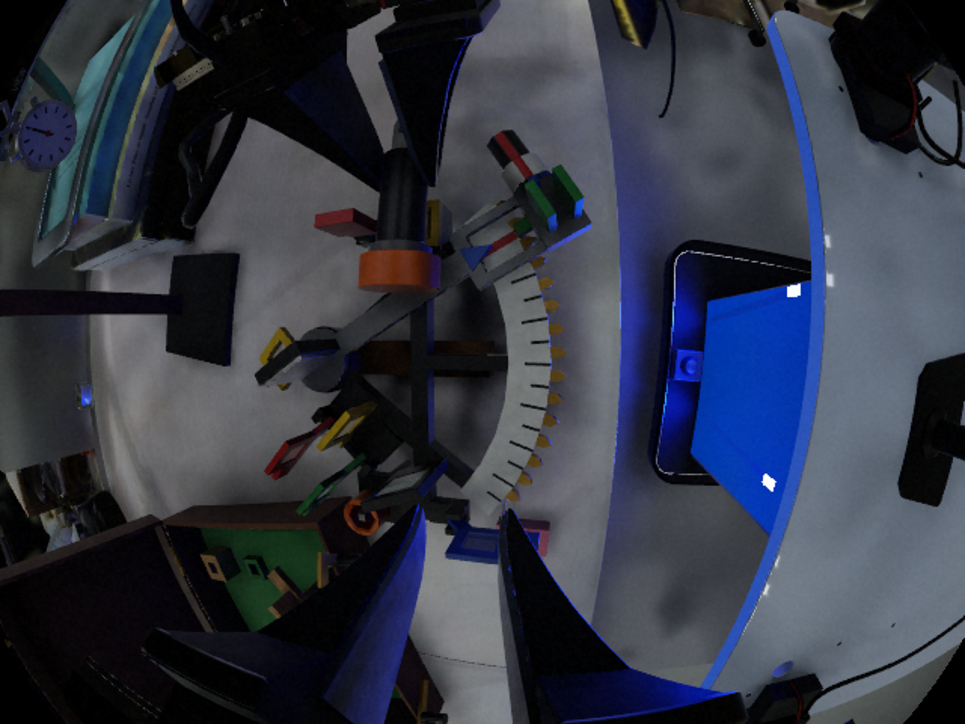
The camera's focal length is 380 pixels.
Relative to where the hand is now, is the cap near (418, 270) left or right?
Left

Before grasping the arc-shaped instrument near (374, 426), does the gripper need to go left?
Yes

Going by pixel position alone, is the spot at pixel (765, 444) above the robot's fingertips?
Yes

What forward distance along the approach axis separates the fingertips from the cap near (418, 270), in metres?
0.057 m

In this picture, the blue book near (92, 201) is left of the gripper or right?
Left

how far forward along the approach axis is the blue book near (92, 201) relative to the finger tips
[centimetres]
10.3 cm

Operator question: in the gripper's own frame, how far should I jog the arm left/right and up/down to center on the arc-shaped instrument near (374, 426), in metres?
Left by 0.051 m / down by 0.015 m

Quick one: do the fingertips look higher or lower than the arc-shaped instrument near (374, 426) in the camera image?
Lower

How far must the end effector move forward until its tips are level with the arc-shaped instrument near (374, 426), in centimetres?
7.1 cm

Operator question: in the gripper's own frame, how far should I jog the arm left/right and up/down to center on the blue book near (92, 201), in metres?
Left by 0.302 m / up by 0.133 m

